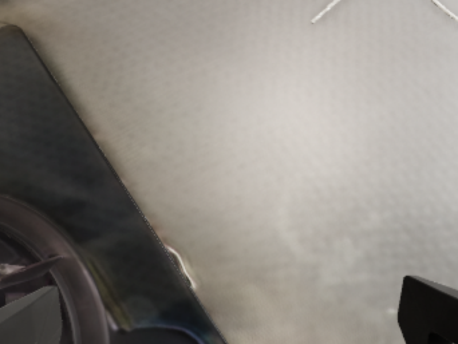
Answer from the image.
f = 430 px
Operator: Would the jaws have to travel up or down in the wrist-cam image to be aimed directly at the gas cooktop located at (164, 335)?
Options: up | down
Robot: down
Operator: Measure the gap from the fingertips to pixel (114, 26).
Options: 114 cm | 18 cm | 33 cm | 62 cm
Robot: 33 cm
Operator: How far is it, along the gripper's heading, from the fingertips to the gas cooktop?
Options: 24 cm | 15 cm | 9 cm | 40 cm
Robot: 15 cm
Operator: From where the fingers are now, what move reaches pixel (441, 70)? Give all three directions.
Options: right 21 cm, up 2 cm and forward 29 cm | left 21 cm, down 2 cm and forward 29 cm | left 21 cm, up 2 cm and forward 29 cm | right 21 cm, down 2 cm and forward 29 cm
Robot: right 21 cm, up 2 cm and forward 29 cm
